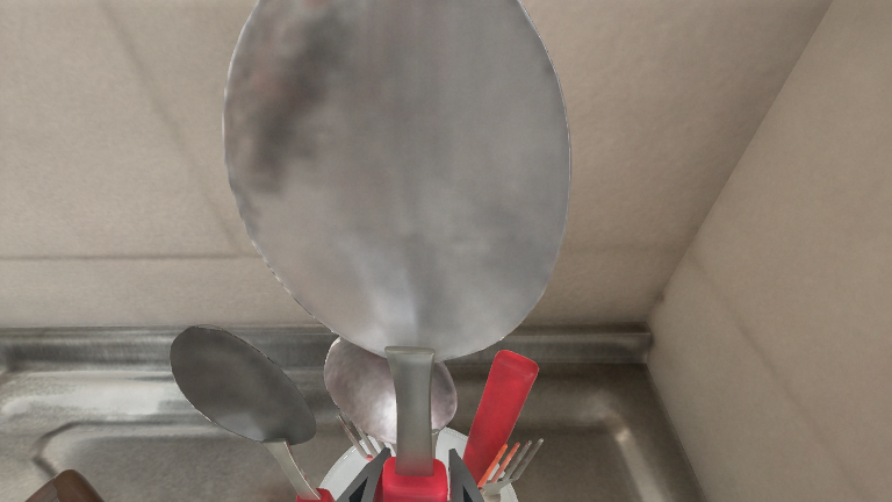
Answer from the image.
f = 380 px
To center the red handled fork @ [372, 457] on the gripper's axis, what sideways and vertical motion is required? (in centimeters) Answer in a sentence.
The in-plane displacement from the gripper axis to the red handled fork @ [372, 457] amounts to 2.7 cm to the left and 7.2 cm down.
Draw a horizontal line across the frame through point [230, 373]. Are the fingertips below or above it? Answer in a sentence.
The fingertips appear below point [230, 373] in the frame.
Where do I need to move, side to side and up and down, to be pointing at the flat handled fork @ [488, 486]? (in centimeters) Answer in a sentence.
Move the gripper 2.4 cm to the right and 7.4 cm down.
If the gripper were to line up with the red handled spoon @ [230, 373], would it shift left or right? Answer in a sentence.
I'm going with left.
